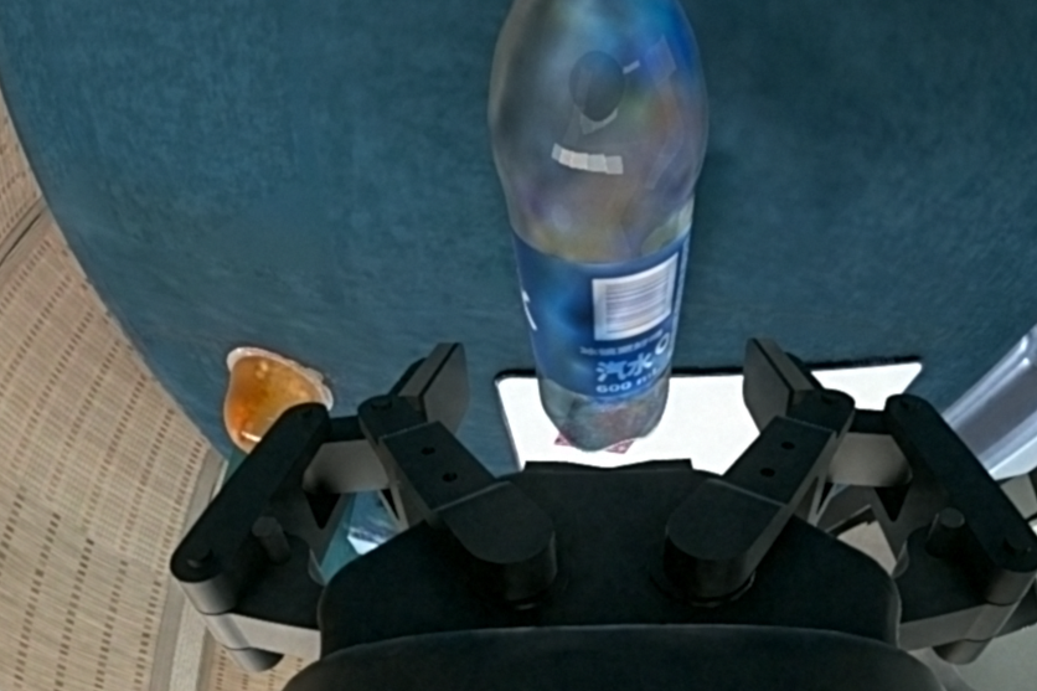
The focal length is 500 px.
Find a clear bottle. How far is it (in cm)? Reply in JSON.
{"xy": [600, 49], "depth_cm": 10.7}
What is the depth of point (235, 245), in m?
0.224
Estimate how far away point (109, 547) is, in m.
0.428
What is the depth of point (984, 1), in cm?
13.2
